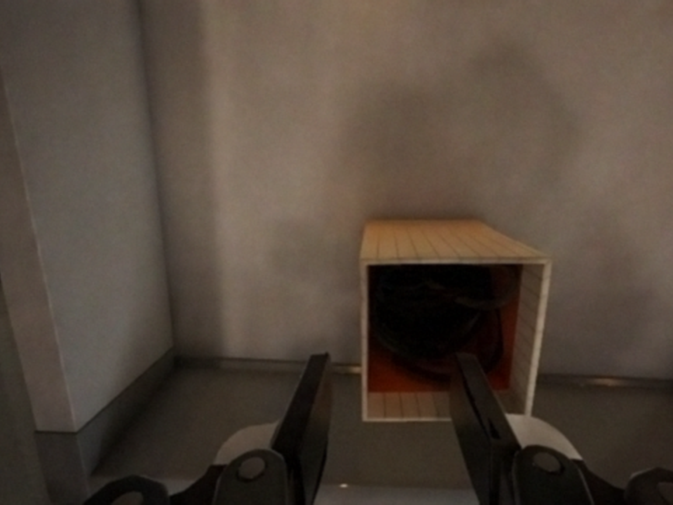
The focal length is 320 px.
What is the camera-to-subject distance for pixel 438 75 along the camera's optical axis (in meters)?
0.159

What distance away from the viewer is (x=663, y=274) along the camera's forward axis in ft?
0.552

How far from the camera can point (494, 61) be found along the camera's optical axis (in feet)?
0.504

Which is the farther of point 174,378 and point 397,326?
point 174,378

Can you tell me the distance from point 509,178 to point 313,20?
12.8cm

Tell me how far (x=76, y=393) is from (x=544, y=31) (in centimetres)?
26.8

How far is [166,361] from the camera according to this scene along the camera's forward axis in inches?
8.22

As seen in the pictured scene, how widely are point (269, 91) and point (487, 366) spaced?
0.169 m

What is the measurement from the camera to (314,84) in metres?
0.168

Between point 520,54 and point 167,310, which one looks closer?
point 520,54

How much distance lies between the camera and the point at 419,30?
0.155 metres

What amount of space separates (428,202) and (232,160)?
109mm

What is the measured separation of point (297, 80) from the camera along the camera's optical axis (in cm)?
16.9

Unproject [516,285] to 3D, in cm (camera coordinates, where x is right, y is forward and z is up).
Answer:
(7.2, 11.9, -1.3)

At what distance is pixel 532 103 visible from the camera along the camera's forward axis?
6.14 inches

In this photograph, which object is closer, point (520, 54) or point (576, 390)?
point (520, 54)

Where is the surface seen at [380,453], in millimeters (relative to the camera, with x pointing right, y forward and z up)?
(23, 158, -99)
